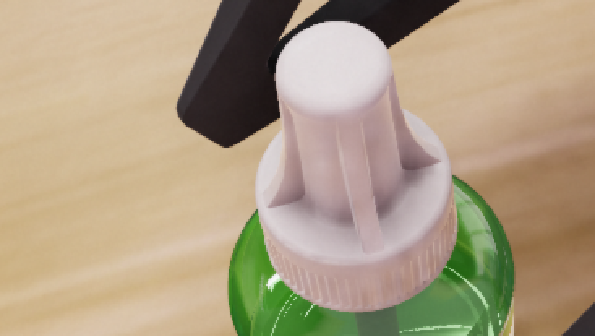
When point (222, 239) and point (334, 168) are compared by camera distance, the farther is point (222, 239).
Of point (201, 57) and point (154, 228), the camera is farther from point (154, 228).
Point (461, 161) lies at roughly 11 inches from the camera.
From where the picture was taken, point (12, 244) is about 11 inches away.
